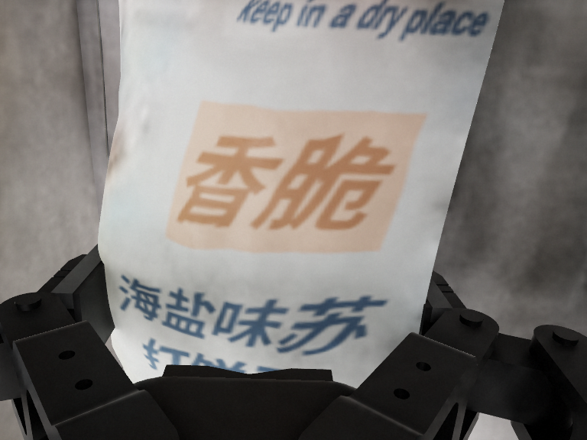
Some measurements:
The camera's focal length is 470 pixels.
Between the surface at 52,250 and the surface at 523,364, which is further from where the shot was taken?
The farther one is the surface at 52,250.
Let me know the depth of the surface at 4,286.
Looks like 146 mm.
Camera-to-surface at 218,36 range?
That's 109 mm.
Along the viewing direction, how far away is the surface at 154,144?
Depth: 114 mm.
